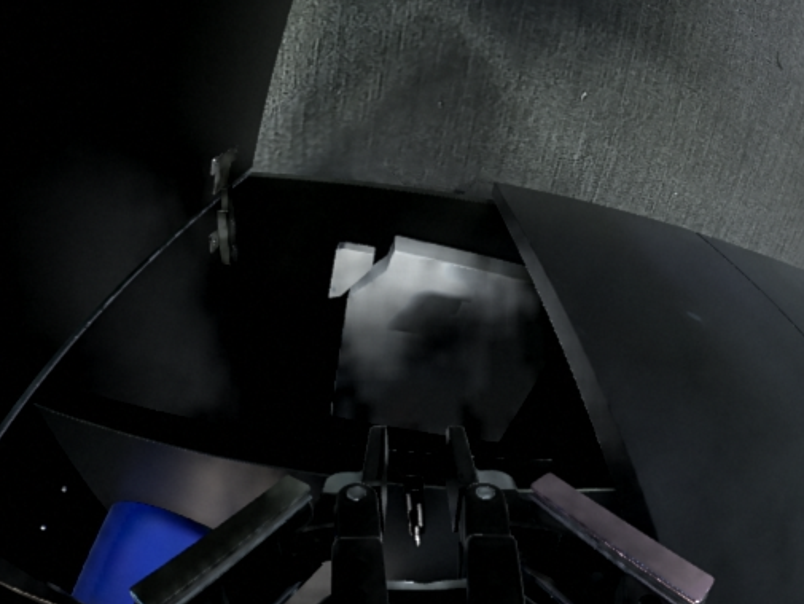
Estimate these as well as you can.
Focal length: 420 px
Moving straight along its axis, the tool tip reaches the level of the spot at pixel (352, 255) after 34.9 centimeters.
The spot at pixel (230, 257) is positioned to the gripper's left.
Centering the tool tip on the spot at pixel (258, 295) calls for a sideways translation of 19.9 centimeters left.
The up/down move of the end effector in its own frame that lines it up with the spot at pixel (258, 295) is 2.9 centimeters down.
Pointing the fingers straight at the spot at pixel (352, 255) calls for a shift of 6.2 centimeters left and 2.9 centimeters up.
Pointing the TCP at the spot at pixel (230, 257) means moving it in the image up.
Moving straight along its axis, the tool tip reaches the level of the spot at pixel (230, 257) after 27.0 centimeters.
